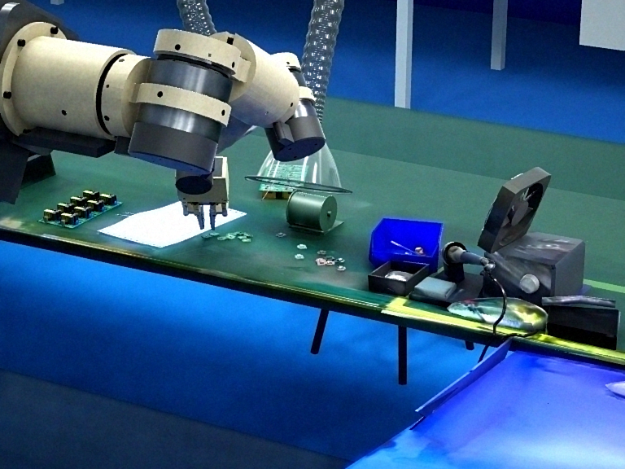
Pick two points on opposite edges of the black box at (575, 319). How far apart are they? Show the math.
Actual size ≈ 11.0 cm
Opposite edges: (547, 316), (619, 325)
Apparent size = √((619 - 547)² + (325 - 316)²) = 73 px
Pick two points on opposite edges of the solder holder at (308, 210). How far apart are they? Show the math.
Actual size ≈ 8.8 cm
Opposite edges: (286, 207), (335, 216)
Apparent size = √((335 - 286)² + (216 - 207)²) = 50 px
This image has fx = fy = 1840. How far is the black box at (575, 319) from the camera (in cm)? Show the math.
Distance = focal length × actual size / apparent size = 1840 × 11.0 / 73 = 277.3 cm
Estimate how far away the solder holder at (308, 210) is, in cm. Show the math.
Distance = focal length × actual size / apparent size = 1840 × 8.8 / 50 = 323.8 cm
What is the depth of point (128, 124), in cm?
234.4
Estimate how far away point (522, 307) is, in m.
2.79
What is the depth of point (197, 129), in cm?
229.2
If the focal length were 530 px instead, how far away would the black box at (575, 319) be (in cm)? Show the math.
Distance = focal length × actual size / apparent size = 530 × 11.0 / 73 = 79.9 cm
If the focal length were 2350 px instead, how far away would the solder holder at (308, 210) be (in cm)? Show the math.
Distance = focal length × actual size / apparent size = 2350 × 8.8 / 50 = 413.6 cm
